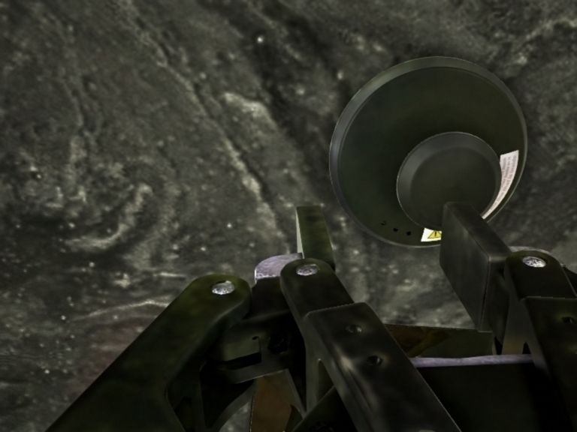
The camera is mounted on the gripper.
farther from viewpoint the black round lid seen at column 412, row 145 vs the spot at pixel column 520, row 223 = the spot at pixel column 520, row 223
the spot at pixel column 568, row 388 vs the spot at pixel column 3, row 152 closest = the spot at pixel column 568, row 388
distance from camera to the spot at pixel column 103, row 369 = 29 centimeters
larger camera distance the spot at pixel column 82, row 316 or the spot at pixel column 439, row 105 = the spot at pixel column 82, row 316
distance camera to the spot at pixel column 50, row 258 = 26 centimeters
